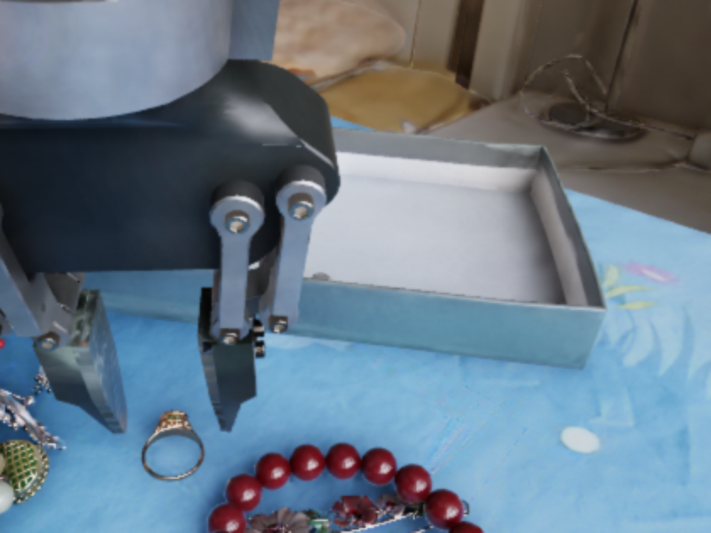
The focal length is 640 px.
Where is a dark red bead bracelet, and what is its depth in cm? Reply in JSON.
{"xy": [246, 488], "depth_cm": 20.2}
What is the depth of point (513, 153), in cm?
40.3
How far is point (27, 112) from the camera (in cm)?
9.5
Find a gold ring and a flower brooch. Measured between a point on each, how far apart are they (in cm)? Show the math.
Gold ring: at (166, 420), depth ≈ 23.2 cm
Flower brooch: at (285, 527), depth ≈ 19.7 cm
Difference across the image ≈ 5.1 cm
Depth difference = 23.2 − 19.7 = 3.5 cm
Distance = √(difference across the image² + depth difference²) = √(5.1² + 3.5²) = 6.2 cm
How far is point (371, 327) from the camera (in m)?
0.277
